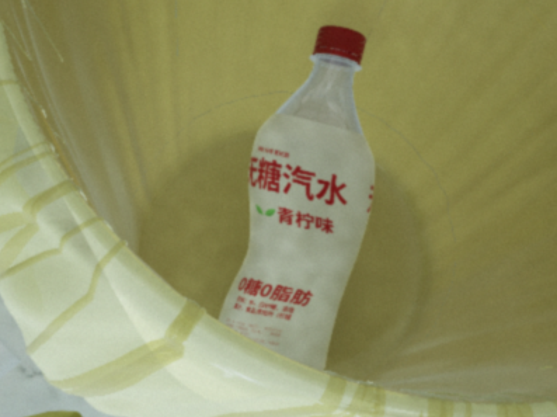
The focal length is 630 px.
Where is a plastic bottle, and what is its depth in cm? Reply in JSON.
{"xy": [303, 160], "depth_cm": 36.8}
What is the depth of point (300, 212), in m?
0.370
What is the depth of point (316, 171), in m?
0.370
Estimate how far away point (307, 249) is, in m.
0.370
